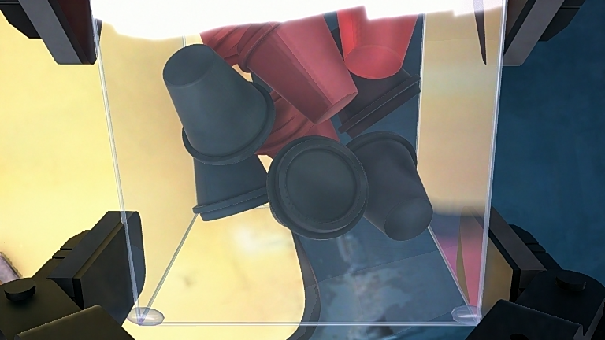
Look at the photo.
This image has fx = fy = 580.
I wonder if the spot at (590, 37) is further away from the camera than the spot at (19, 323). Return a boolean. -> true
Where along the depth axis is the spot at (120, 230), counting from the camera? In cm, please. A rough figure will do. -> 13
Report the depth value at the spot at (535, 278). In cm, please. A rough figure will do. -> 11
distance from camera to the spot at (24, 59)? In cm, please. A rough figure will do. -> 28
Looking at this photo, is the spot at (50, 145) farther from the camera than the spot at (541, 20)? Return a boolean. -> true
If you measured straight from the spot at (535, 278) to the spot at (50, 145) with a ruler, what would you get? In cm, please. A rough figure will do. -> 25
